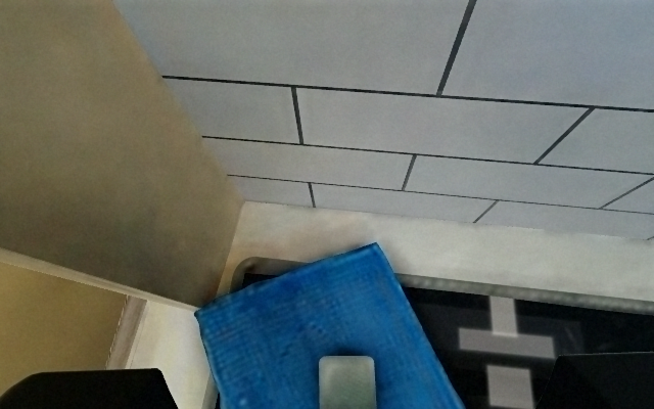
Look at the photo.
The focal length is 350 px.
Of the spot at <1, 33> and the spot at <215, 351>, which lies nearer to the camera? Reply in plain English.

The spot at <1, 33> sits closer.

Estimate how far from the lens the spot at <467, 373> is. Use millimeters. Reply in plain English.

About 177mm.

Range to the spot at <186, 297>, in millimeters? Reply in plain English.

The depth is 167mm.

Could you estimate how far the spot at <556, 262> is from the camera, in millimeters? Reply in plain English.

Its depth is about 201mm.

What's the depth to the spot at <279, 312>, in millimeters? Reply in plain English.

Roughly 184mm.

